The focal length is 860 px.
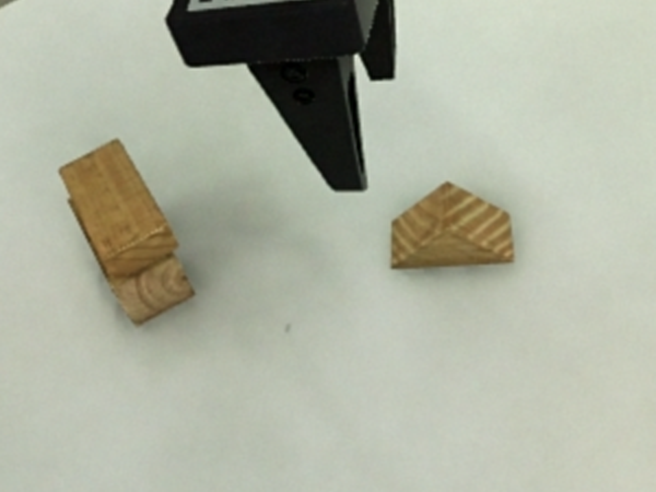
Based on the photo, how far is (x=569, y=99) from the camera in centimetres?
39.0

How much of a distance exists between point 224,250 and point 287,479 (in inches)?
4.36

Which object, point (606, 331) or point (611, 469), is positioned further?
point (606, 331)

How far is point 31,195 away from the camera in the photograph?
0.413 metres

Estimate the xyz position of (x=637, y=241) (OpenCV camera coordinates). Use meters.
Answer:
(0.116, -0.001, 0.340)

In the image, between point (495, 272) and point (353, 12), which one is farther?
point (495, 272)

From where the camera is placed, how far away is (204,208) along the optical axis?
388mm

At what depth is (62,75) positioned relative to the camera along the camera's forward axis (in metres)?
0.466

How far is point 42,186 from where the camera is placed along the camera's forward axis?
415 millimetres

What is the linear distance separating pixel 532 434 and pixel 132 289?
15.9 cm

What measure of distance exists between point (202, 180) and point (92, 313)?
3.25 inches

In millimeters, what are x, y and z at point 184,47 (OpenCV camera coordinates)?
(-37, -51, 221)

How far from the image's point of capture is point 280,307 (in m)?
0.348

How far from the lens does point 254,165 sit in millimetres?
399

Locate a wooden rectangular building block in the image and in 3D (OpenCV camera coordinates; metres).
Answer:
(123, 215), at (-0.081, -0.012, 0.332)

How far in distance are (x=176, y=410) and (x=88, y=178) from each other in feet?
0.337

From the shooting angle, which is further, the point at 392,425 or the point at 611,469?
the point at 392,425

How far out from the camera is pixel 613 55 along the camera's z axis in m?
0.401
